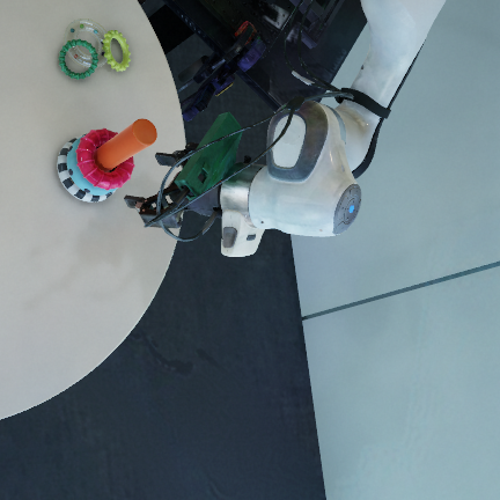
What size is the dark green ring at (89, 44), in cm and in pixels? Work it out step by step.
True span ≈ 6.2 cm
Opposite edges: (64, 72), (92, 45)
Span in pixels = √((92 − 64)² + (72 − 45)²) = 39 px
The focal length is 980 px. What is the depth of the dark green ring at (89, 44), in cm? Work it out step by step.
Depth = focal length × true span / span in pixels = 980 × 6.2 / 39 = 155.8 cm
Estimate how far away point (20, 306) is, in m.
1.433
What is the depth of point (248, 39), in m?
1.822
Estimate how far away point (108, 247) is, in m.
1.533
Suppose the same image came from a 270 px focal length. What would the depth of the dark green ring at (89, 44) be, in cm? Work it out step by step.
Depth = focal length × true span / span in pixels = 270 × 6.2 / 39 = 42.9 cm
